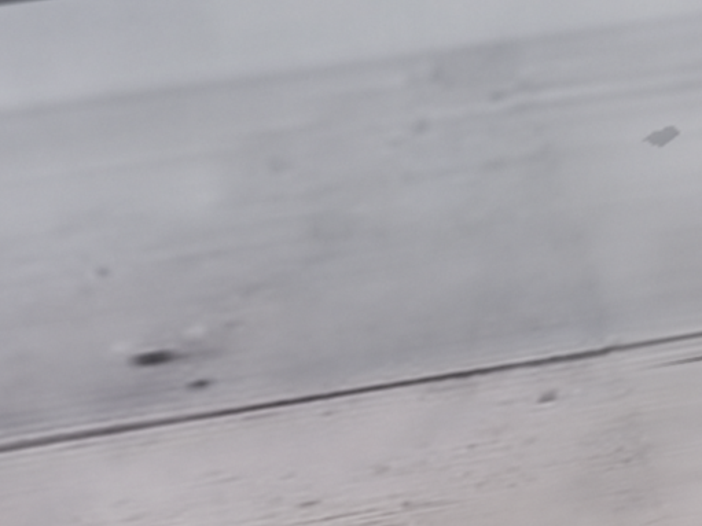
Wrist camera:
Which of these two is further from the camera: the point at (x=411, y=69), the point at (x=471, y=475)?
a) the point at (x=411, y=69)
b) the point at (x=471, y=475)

b) the point at (x=471, y=475)

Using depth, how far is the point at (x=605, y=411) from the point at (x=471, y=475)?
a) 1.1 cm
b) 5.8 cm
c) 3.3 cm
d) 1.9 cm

c) 3.3 cm

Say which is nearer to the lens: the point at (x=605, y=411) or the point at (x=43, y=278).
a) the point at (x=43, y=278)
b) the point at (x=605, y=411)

a) the point at (x=43, y=278)

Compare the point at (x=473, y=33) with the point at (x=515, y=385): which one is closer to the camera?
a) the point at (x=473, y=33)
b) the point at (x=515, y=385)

a) the point at (x=473, y=33)

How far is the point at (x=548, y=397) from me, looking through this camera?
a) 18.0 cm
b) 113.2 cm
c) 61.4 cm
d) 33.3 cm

a) 18.0 cm

